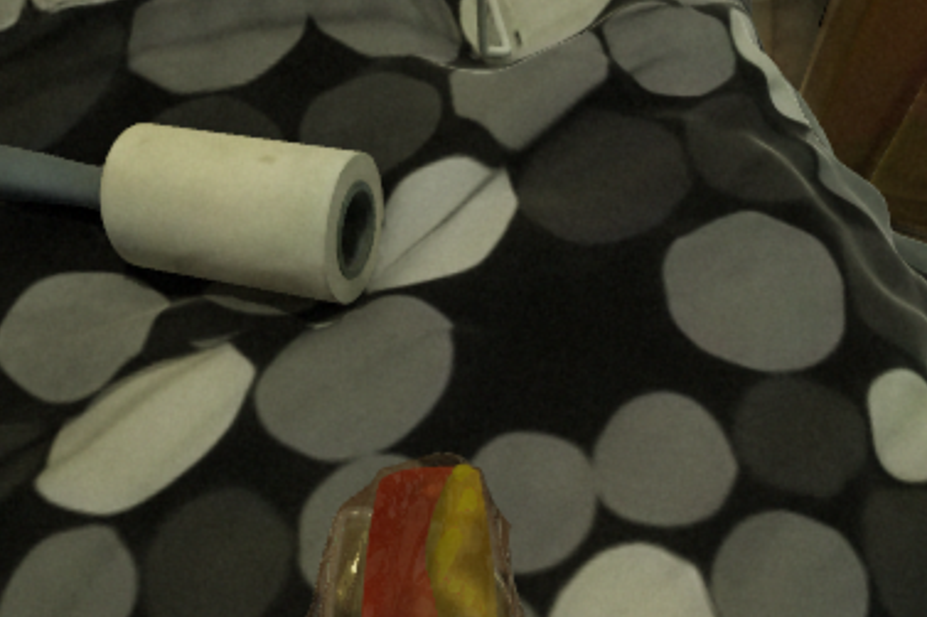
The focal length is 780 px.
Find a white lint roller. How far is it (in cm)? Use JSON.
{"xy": [143, 200], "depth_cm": 31.0}
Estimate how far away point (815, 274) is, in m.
0.324
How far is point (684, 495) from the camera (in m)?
0.258
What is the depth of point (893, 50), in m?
1.056
